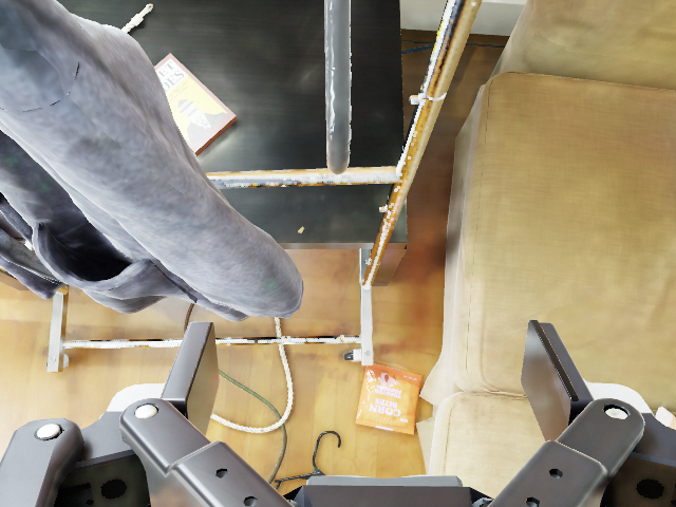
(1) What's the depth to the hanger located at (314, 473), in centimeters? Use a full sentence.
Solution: The distance from the camera to the hanger located at (314, 473) is 156.5 centimeters.
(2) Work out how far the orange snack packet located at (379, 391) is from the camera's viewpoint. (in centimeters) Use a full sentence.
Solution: The camera is separated from the orange snack packet located at (379, 391) by 159.0 centimeters.
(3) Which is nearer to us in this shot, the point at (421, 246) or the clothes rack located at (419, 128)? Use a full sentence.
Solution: Comparing the point at (421, 246) and the clothes rack located at (419, 128), the smaller distance from the camera belongs to the clothes rack located at (419, 128).
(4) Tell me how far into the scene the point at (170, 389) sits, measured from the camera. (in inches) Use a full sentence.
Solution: Relative to the camera, the point at (170, 389) sits at a depth of 6.1 inches.
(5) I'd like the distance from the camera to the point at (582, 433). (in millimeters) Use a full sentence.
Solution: The point at (582, 433) lies at roughly 137 millimeters from the camera.
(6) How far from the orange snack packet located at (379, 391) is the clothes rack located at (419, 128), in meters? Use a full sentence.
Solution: The straight-line distance between the clothes rack located at (419, 128) and the orange snack packet located at (379, 391) is 1.033 meters.
